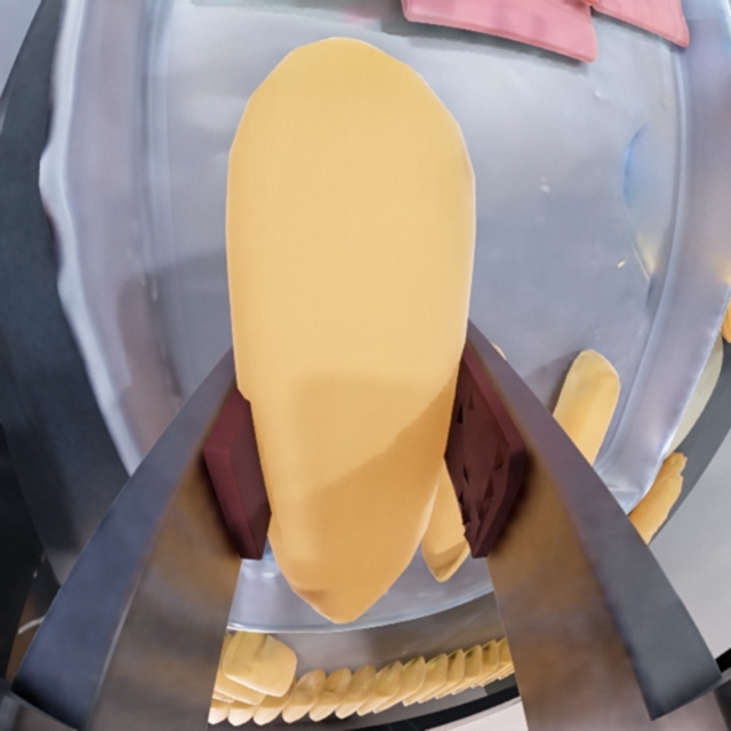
<question>closer one? the yellow food slab at [339, 407] / the elongated food slab at [294, 711]
Tell me briefly.</question>
<answer>the yellow food slab</answer>
<question>closer one? point [345, 310] / point [170, 406]
Tell me briefly.</question>
<answer>point [345, 310]</answer>
<question>closer one? point [82, 90] / point [149, 408]
Tell me briefly.</question>
<answer>point [82, 90]</answer>
<question>closer one? point [697, 390] / point [11, 238]
Tell me briefly.</question>
<answer>point [11, 238]</answer>
<question>Please tell me the depth of point [689, 299] as seen from the camera. Report lengths in mm. Tell me briefly.</question>
<answer>Depth: 186 mm.</answer>
<question>I want to know how far point [82, 90] is from the elongated food slab at [294, 711]. Report lengths in mm. Tell me briefly.</question>
<answer>approx 538 mm</answer>
<question>What's the distance between point [149, 408] and the yellow food slab at [339, 407]? Report lengths in mm. Tell me briefly.</question>
<answer>It's about 111 mm.</answer>
